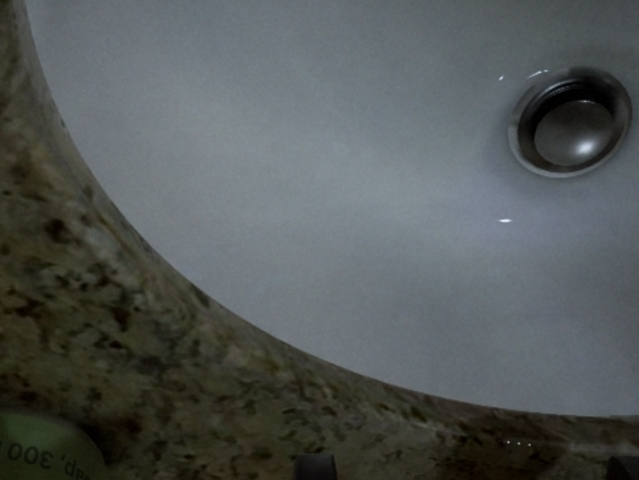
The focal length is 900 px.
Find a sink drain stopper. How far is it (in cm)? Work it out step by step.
Pixel: (565, 120)
Edges: (543, 158), (599, 103)
Span in the image = √((599 − 543)² + (158 − 103)²) = 78 px
Actual span ≈ 3.6 cm
Depth = focal length × actual span / span in the image = 900 × 3.6 / 78 = 41.5 cm
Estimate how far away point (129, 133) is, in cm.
33.3
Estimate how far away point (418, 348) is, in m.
0.40
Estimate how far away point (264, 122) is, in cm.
38.7
